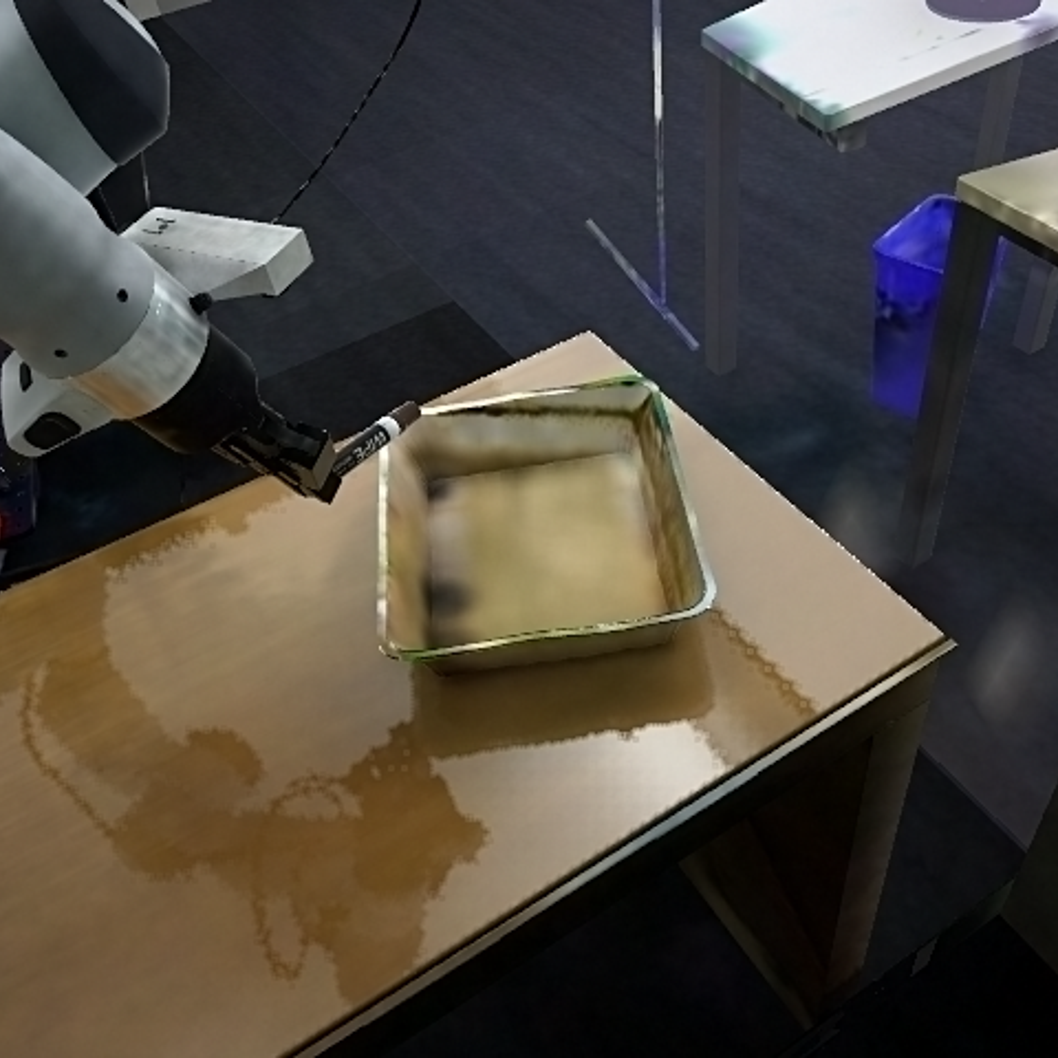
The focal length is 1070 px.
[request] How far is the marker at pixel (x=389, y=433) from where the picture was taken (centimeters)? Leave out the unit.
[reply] 81.2
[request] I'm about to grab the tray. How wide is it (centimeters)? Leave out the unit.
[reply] 25.7
